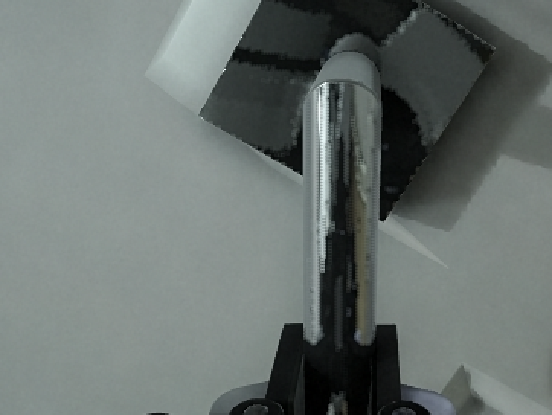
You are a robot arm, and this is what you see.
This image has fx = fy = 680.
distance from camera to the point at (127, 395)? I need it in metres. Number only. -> 0.258
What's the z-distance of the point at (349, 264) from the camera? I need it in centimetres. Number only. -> 15.8
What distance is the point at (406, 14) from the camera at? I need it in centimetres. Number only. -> 18.8
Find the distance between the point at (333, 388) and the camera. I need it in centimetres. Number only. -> 16.9
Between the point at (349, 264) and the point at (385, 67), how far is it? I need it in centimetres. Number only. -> 6.7
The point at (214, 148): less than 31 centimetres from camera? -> yes
